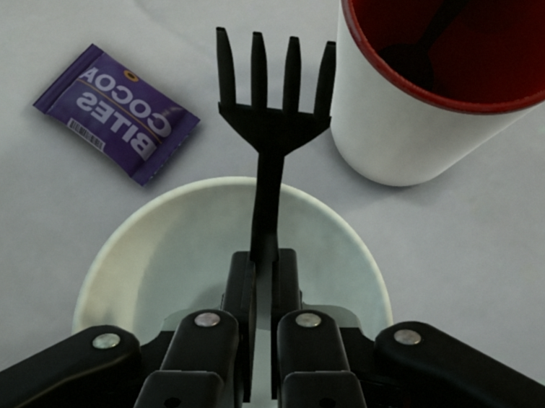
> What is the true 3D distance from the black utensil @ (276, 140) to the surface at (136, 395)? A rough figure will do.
My estimate is 6 cm.
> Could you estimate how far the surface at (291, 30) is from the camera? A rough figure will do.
The depth is 31 cm.
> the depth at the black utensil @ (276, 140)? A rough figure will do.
Roughly 12 cm from the viewpoint.
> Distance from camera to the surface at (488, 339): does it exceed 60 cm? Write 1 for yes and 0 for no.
0
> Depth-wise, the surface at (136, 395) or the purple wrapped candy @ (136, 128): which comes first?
That's the surface at (136, 395).
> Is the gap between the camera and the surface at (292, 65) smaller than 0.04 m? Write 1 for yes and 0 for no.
0
